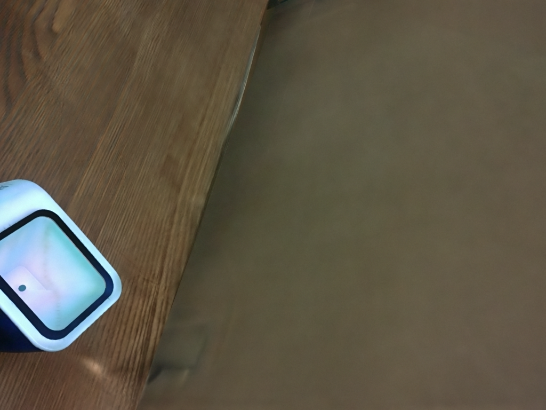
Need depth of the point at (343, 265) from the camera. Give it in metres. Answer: Approximately 0.532 m.
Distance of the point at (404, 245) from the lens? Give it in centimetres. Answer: Around 50.9 cm.
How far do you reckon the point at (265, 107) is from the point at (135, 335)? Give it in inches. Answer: Roughly 14.1 in in a straight line.
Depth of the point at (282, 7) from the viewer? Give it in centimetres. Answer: It's roughly 92.0 cm from the lens.
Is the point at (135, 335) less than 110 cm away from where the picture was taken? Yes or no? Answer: Yes
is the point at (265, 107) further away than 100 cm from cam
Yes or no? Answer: No
